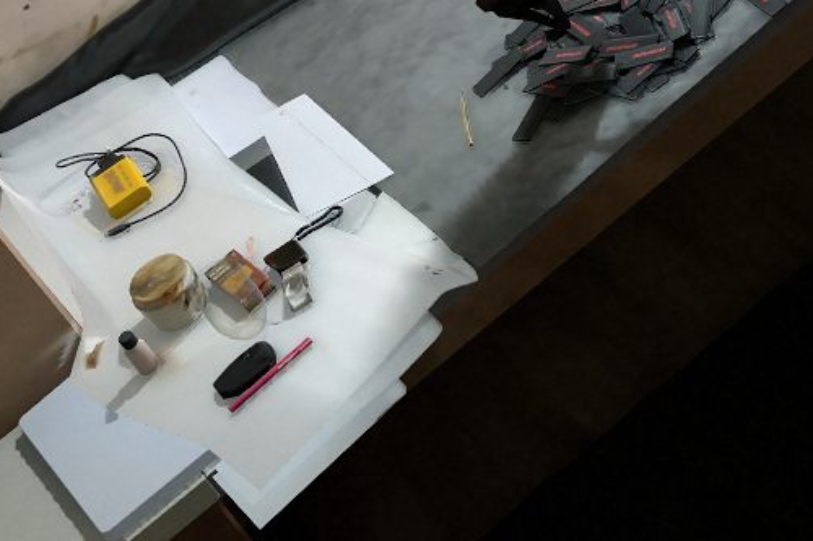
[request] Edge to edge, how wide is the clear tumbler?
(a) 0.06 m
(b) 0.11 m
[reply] a
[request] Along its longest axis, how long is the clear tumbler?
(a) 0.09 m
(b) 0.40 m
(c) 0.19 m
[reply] a
